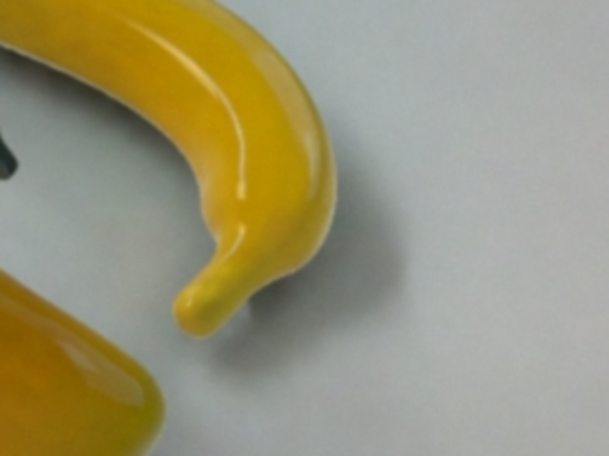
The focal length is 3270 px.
Distance from the yellow banana at pixel <249, 102> to point <583, 446>? 0.132m.
Depth estimate for the yellow banana at pixel <249, 102>, please. 0.906m.
depth from camera for point <257, 133> 0.899m.
Give me the depth of point <583, 446>. 0.878m.
depth from camera for point <401, 138> 0.954m.
Roughly how far is point <193, 120> from point <251, 65> in the actual scene? 0.022m.
